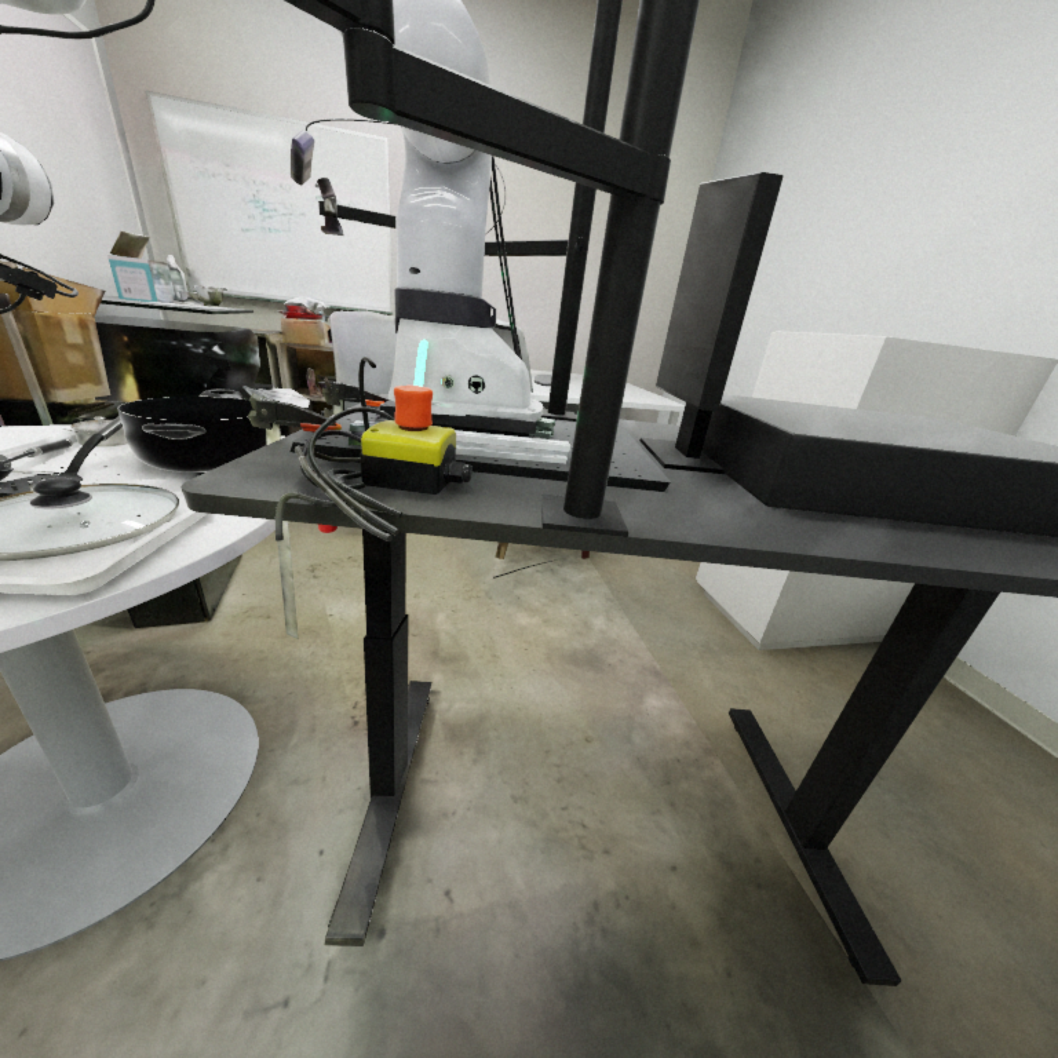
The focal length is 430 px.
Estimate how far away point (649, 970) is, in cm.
78.4
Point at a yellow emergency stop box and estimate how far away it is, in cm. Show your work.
Pixel: (391, 458)
Endpoints: (361, 451), (469, 464)
Size in the image = sqrt((469 - 361)**2 + (464 - 451)**2) = 109 px
Physical size ~ 10.8 cm
Depth = focal length * physical size / size in the image = 430 * 10.8 / 109 = 42.6 cm
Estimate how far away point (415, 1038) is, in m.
0.683
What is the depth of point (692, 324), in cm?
62.9
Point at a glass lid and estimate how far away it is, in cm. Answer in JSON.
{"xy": [43, 521], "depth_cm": 55.0}
